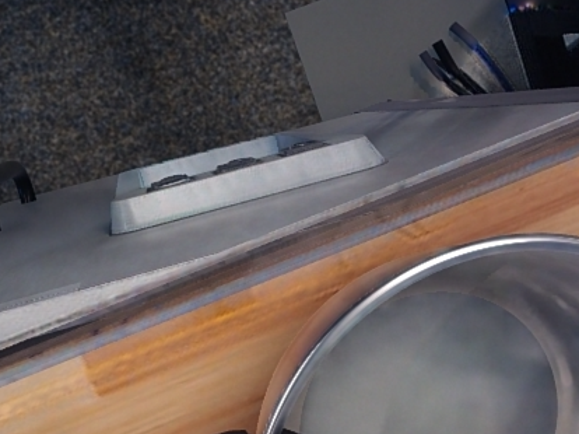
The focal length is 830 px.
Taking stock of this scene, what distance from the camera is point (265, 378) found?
8.56 inches

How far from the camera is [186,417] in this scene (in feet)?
0.704

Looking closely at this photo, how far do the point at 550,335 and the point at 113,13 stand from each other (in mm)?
564

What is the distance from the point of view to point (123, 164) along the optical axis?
0.717 m

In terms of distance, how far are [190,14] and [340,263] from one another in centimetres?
54.0

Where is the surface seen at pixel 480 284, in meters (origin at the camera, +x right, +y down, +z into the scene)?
(0.050, 0.018, 0.219)

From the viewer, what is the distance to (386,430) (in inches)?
8.63

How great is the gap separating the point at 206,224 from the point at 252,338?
0.072m

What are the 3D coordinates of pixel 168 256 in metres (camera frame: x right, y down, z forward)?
(-0.035, 0.011, 0.234)

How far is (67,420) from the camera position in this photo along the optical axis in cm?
20.9

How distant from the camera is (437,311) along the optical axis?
21.8 centimetres

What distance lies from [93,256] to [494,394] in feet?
0.431

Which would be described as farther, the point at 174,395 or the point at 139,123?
the point at 139,123

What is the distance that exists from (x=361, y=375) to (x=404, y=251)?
3.5 centimetres

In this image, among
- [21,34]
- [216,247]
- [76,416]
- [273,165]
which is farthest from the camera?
[21,34]

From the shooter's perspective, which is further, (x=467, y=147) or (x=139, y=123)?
(x=139, y=123)

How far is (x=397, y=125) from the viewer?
0.494 meters

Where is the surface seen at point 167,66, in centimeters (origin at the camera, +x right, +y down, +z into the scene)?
(-10.7, -13.1, 71.5)

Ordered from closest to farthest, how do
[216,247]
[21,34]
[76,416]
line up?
[76,416] < [216,247] < [21,34]

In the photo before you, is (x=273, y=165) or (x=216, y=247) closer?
(x=216, y=247)

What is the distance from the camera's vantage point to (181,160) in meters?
0.476

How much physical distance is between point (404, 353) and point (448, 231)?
34mm

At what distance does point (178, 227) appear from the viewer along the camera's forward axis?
0.288 metres
